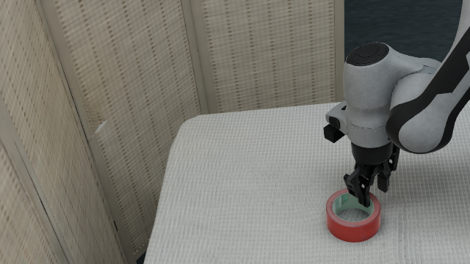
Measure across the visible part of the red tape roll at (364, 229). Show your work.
Real size ~ 10.3 cm
Edges: (326, 214), (380, 217)
Apparent size = sqrt((380 - 326)**2 + (217 - 214)**2) = 54 px
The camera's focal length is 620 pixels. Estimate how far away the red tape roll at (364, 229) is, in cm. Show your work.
Distance = focal length * real size / apparent size = 620 * 10.3 / 54 = 118.3 cm
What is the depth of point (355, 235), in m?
1.184
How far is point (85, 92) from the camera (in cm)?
170.6
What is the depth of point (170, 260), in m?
1.221
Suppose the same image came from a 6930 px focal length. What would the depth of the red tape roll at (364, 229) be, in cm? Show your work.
Distance = focal length * real size / apparent size = 6930 * 10.3 / 54 = 1321.8 cm
